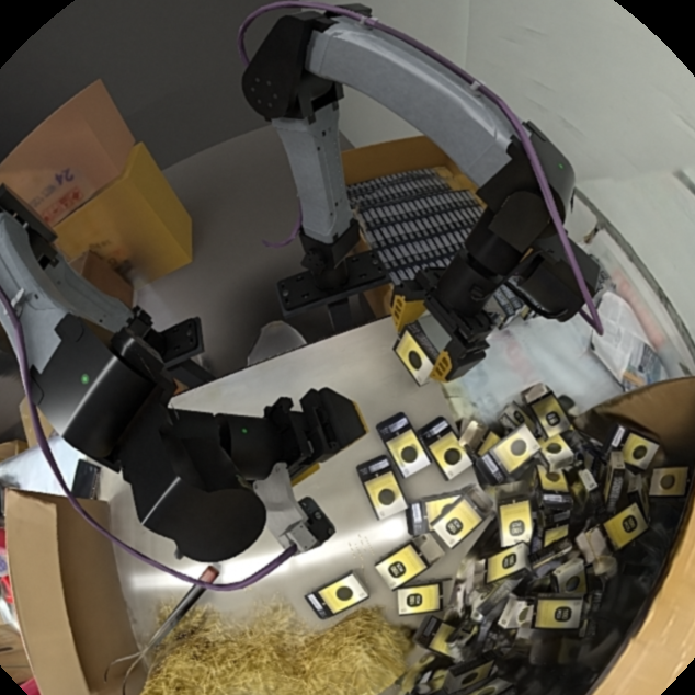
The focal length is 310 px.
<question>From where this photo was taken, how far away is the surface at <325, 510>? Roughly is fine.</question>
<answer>The depth of the surface at <325, 510> is 17 inches.</answer>
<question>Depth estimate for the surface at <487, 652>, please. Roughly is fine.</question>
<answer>The surface at <487, 652> has a depth from the camera of 9 inches.</answer>
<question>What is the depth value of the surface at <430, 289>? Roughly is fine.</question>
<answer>Measured from the camera, the surface at <430, 289> is 12 inches away.</answer>
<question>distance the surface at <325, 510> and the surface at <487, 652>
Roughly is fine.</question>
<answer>Straight-line distance, the surface at <325, 510> to the surface at <487, 652>: 13 inches.</answer>
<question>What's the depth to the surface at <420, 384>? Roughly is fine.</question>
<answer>The distance from the camera to the surface at <420, 384> comes out to 15 inches.</answer>
